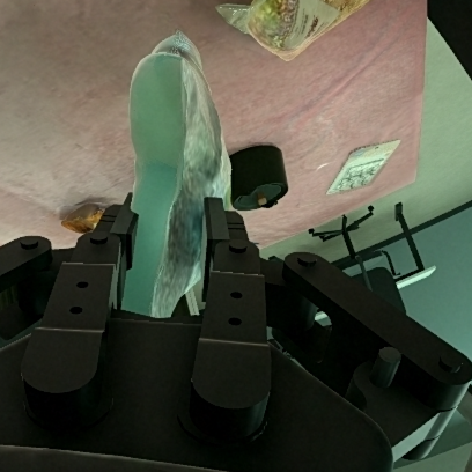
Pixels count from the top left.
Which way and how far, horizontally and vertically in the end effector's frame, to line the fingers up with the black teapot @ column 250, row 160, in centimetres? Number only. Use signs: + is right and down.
[7.7, 9.0]
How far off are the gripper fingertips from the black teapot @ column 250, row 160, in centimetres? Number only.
41.2
